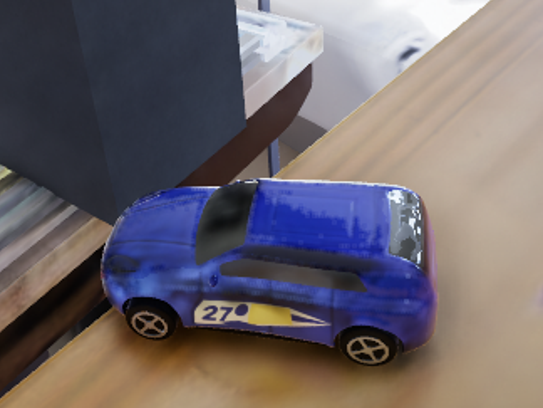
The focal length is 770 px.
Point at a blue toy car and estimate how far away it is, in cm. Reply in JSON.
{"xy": [364, 269], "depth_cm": 13.8}
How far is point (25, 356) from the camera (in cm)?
57.2
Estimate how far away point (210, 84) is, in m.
0.542
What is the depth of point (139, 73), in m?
0.481
